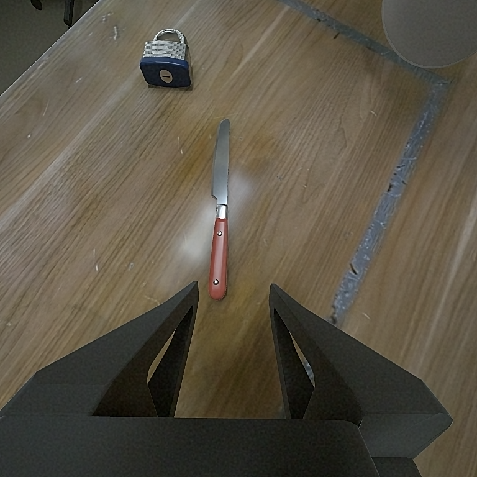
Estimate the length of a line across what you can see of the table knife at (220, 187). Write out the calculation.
Physical size ~ 21.0 cm
Endpoints: (217, 299), (222, 120)
Apparent size = sqrt((222 - 217)**2 + (299 - 120)**2) = 179 px
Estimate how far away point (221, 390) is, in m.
0.178
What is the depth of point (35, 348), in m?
0.176
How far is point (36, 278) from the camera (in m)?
0.187
